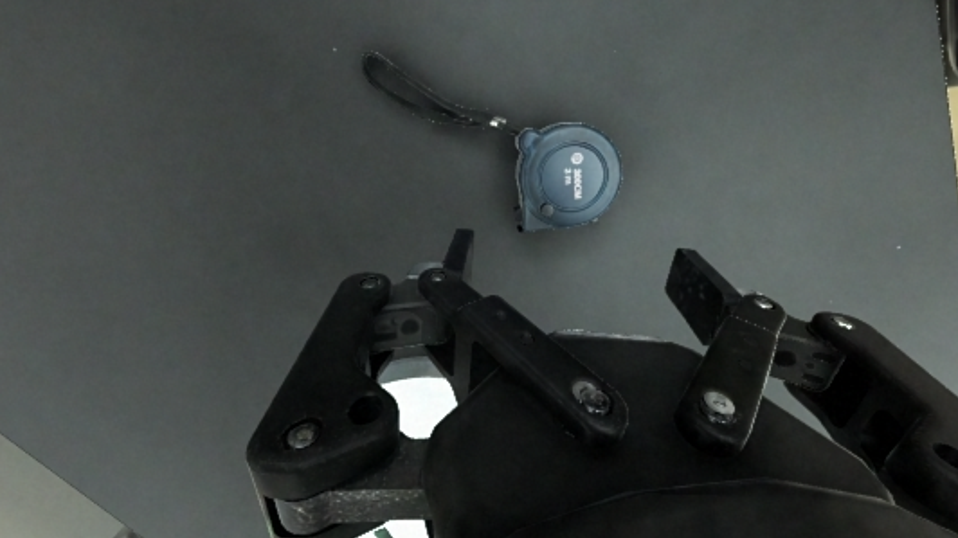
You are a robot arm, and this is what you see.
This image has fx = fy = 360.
> In the wrist image, what vertical offset does point (139,441) have from the end effector's pointing axis in centimetres? A rough figure will do. Format: JSON Use signs: + is up.
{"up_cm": -17}
> Give the along-axis distance from the fingertip plane to the blue measuring tape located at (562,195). Give it in centimetres. A rough figure will do. Format: JSON
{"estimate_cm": 5}
> Robot, how far forward along the approach axis is point (8,191) from your fingertips in centimetres? A rough figure will do. Format: JSON
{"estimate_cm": 4}
> The gripper needs to line up with point (139,441); what side-to-side move does that take in centimetres? A rough figure will do. Format: JSON Use signs: + is right.
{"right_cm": -29}
> alignment move for point (8,191) in centimetres? A rough figure will do. Format: JSON Count right and up as positive.
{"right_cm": -31, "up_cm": 1}
> camera to point (139,441) distance pls
Give it in centimetres. A rough figure will do. Format: JSON
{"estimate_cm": 26}
